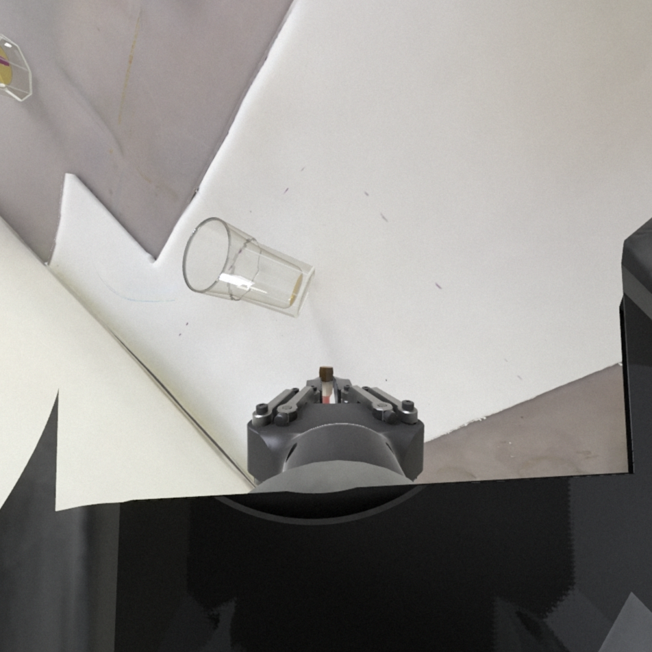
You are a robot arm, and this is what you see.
### does pixel (x=350, y=390) sit closer to the lens than the drinking glass located at (x=251, y=264) does
(Y/N)
Y

### does pixel (x=572, y=149) sit closer to the lens than pixel (x=173, y=574) does
(Y/N)
N

### does pixel (x=353, y=374) sit closer to the lens than pixel (x=440, y=202) does
(Y/N)
N

### How much distance separates the camera from pixel (x=38, y=394) (cm)? Digits only.
25.5

### I want to know how far pixel (x=537, y=376) is from the camera. Answer in cm. Digits only.
27.0

### Estimate the distance that separates the drinking glass located at (x=251, y=264) and pixel (x=537, y=376). Answer in cm. Digits only.
34.4

### how far is it pixel (x=440, y=202) to pixel (x=572, y=149)
Answer in cm. Digits only.
10.1

